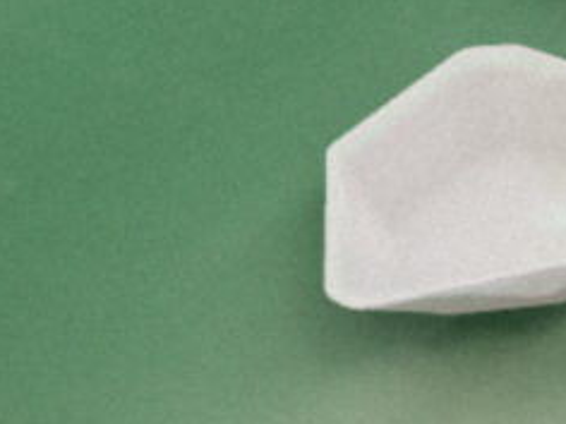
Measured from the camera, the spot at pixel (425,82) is 0.575 m away.
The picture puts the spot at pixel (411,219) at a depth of 0.561 m.
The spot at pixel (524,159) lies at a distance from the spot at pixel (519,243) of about 0.043 m.
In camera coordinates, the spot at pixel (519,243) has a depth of 0.551 m.
